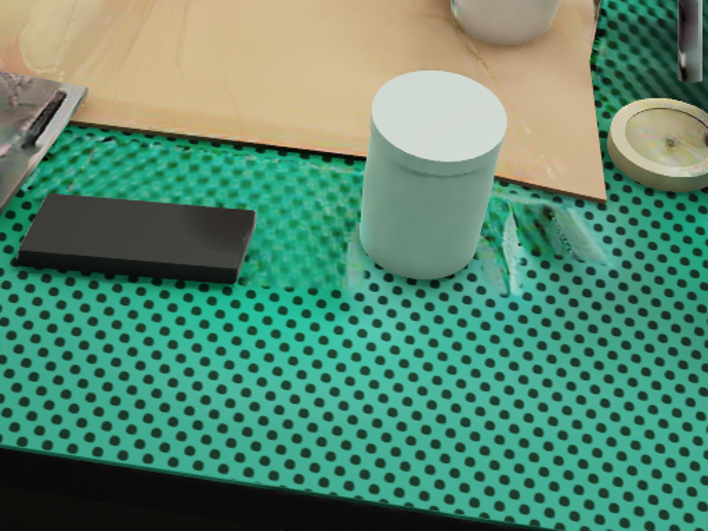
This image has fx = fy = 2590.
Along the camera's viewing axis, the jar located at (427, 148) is one hundred ninety-three centimetres out.
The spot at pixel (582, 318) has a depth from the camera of two hundred one centimetres.
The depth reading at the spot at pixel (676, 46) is two hundred twenty-six centimetres.
